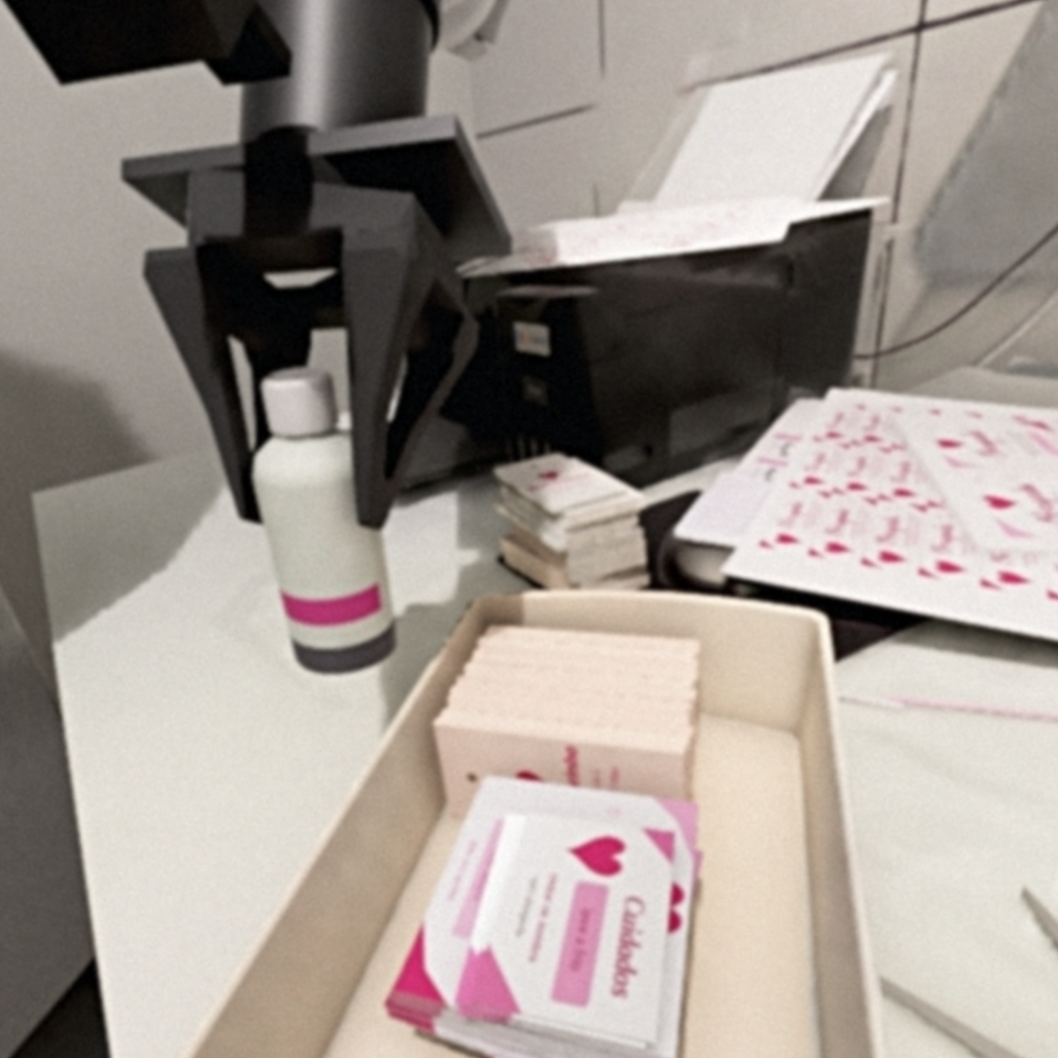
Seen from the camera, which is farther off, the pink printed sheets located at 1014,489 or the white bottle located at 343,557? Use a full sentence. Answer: Comparing the pink printed sheets located at 1014,489 with the white bottle located at 343,557, the object at greater depth is the pink printed sheets.
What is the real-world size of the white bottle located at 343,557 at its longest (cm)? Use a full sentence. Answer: The longest measurement of the white bottle located at 343,557 is around 7.9 cm.
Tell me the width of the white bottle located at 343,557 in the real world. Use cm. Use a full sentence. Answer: The estimated width of the white bottle located at 343,557 is 3.7 cm.
